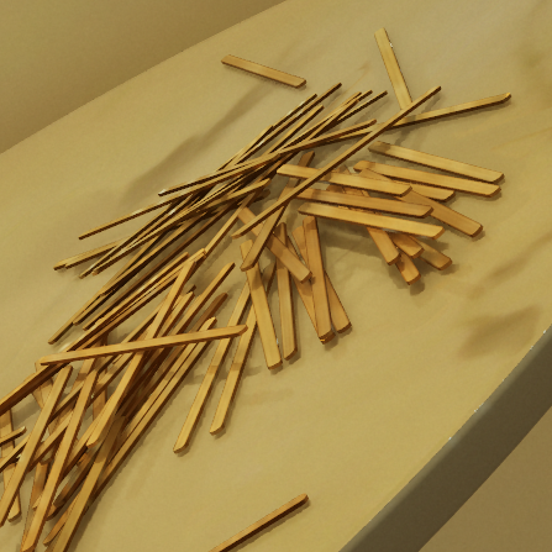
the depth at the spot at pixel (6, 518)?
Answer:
Approximately 101.6 cm
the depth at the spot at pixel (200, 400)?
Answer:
Approximately 103.9 cm
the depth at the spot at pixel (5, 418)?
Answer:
Approximately 115.8 cm
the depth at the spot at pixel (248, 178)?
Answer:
Approximately 121.2 cm
